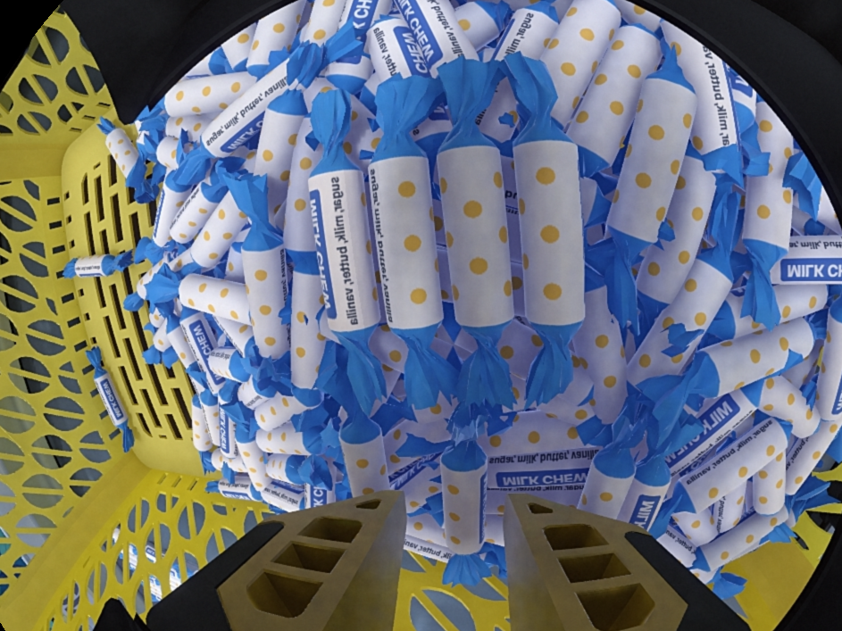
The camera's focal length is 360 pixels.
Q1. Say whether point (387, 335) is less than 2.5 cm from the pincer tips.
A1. No

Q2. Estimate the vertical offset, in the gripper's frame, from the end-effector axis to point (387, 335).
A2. Up 4.3 cm

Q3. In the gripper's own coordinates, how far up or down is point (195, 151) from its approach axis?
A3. Up 9.9 cm

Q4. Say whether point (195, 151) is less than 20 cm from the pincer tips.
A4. Yes

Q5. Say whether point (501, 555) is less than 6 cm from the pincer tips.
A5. Yes

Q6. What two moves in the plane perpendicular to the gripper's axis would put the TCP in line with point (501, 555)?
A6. Right 1.7 cm; down 3.8 cm

